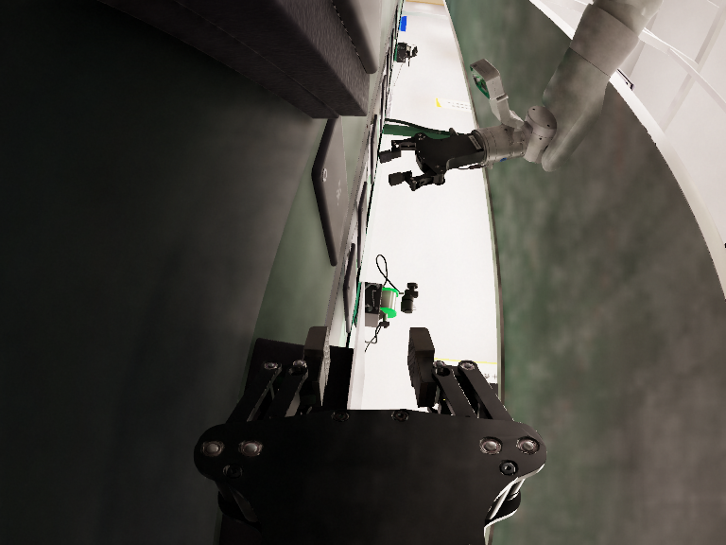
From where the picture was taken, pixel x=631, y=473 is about 25.7 cm away.
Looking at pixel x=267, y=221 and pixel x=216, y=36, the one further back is pixel x=267, y=221.
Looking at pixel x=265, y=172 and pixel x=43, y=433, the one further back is pixel x=265, y=172.
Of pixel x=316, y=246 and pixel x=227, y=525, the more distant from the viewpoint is pixel x=316, y=246.
